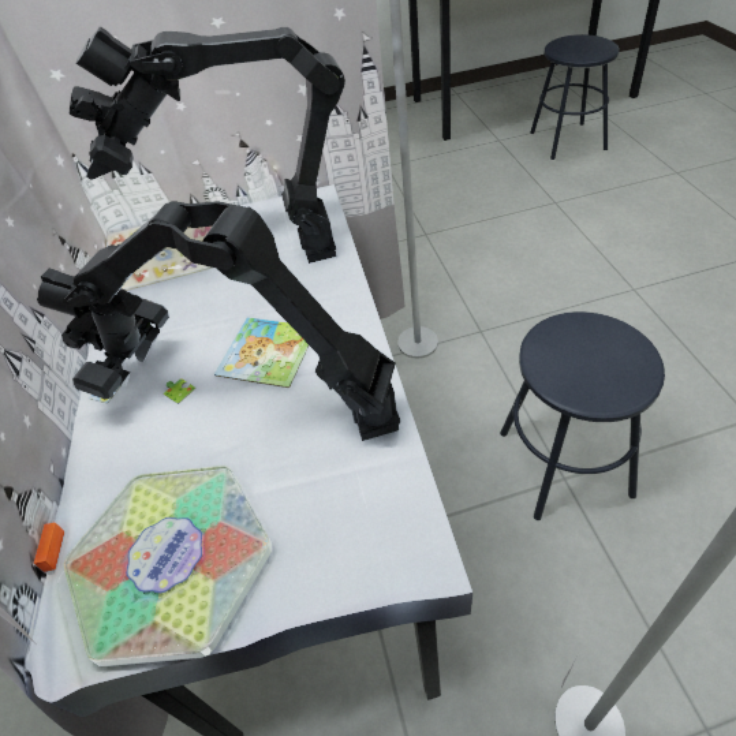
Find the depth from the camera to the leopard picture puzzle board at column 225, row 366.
~1055 mm
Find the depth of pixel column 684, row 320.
~1971 mm
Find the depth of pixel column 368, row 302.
~1126 mm
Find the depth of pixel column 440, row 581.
~781 mm
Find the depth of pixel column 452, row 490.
~1672 mm
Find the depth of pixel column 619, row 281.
~2120 mm
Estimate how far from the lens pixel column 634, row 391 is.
~1264 mm
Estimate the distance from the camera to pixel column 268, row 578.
~810 mm
